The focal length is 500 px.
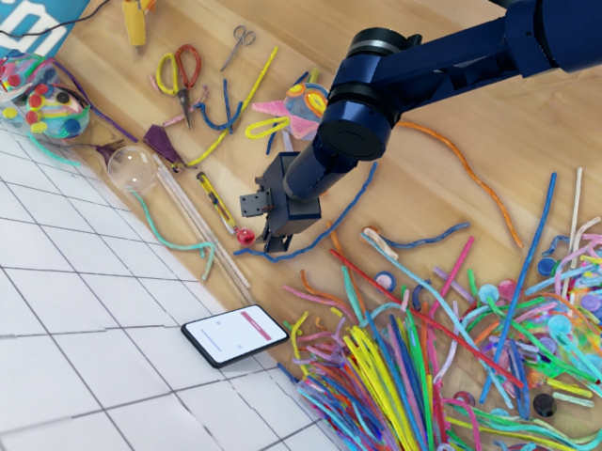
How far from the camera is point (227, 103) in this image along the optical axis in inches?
33.99

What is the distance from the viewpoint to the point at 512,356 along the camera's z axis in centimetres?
60.8

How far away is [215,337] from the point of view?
2.175 feet

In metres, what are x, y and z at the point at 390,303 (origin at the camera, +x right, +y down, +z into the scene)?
(0.123, 0.106, 0.686)

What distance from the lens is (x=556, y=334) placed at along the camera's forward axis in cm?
60.1

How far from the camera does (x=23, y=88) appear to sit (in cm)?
92.9

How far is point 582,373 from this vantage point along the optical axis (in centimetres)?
57.5

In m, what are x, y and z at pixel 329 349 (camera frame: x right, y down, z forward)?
(0.041, 0.180, 0.722)

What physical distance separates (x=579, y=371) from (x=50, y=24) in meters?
1.124

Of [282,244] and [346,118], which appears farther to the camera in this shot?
[282,244]

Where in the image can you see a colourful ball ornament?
(55,110)

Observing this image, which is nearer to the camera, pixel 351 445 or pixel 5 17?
pixel 351 445

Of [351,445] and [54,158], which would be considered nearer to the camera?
[351,445]

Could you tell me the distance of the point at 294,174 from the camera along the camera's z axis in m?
0.518

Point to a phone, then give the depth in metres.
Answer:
[260, 334], 0.718 metres

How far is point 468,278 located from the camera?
2.163ft

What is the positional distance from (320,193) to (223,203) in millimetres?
342

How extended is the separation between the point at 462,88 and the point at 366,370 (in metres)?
0.403
